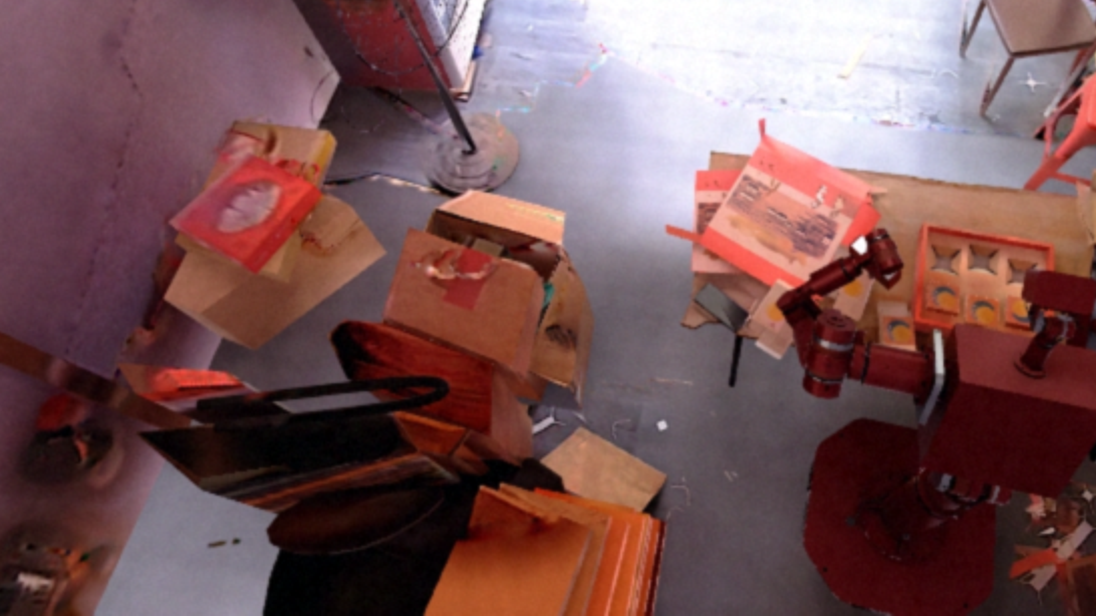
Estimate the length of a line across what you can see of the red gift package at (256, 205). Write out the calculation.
Real span ≈ 34.4 cm
Endpoints: (221, 174), (290, 236)
Apparent span = √((290 − 221)² + (236 − 174)²) = 93 px
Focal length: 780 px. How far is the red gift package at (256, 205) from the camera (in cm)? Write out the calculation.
Depth = focal length × real span / apparent span = 780 × 34.4 / 93 = 288.5 cm
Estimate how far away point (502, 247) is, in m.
2.833
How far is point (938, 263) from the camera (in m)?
2.264
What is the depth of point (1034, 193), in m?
2.362
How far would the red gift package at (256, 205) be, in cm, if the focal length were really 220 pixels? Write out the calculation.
Depth = focal length × real span / apparent span = 220 × 34.4 / 93 = 81.4 cm
